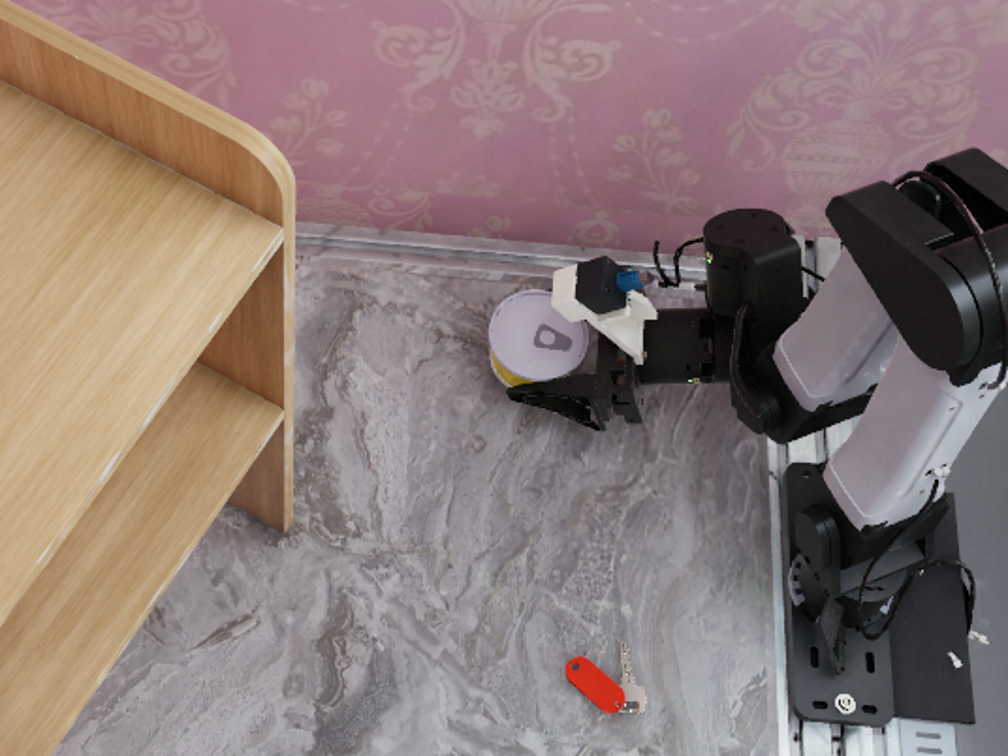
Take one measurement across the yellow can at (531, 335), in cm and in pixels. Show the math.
Physical size ≈ 7.6 cm
Edges: (489, 343), (586, 327)
Size in pixels = √((586 - 489)² + (343 - 327)²) = 98 px
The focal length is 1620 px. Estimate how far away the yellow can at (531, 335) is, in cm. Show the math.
Depth = focal length × physical size / size in pixels = 1620 × 7.6 / 98 = 125.6 cm
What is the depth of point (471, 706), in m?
1.156
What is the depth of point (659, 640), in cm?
118.2
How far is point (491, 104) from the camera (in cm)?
123.2
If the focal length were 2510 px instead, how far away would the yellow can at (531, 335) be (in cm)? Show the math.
Depth = focal length × physical size / size in pixels = 2510 × 7.6 / 98 = 194.7 cm
